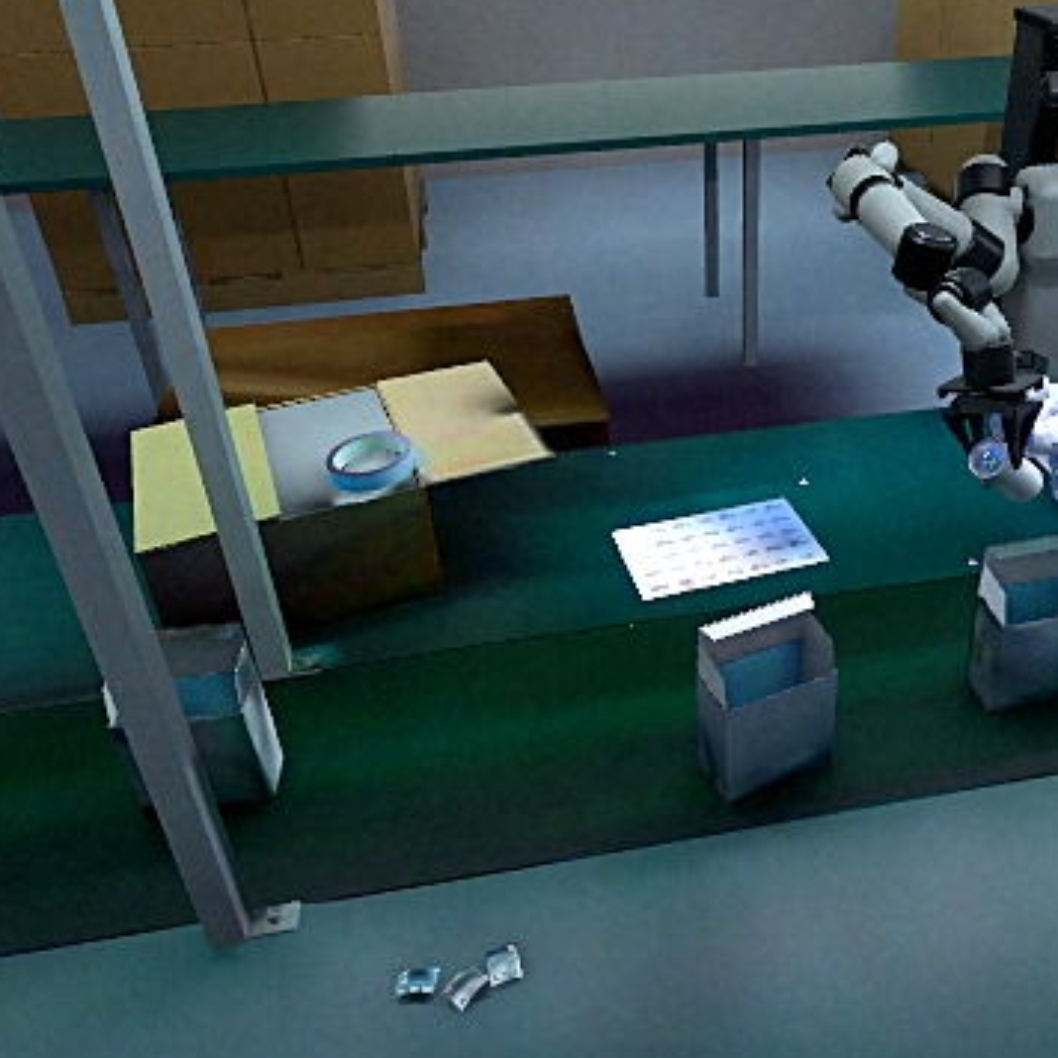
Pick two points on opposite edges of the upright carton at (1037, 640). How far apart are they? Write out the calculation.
Physical size: about 18.1 cm
Opposite edges: (1027, 710), (1053, 535)
Apparent size = sqrt((1053 - 1027)^2 + (710 - 535)^2) = 177 px
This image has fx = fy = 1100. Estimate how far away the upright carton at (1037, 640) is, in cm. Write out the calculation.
Distance from the camera = focal length * physical size / apparent size = 1100 * 18.1 / 177 = 112.5 cm
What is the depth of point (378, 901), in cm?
91.8
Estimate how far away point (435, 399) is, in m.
1.355
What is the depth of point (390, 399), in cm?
135.9
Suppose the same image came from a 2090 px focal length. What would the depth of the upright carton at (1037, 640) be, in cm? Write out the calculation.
Distance from the camera = focal length * physical size / apparent size = 2090 * 18.1 / 177 = 213.7 cm
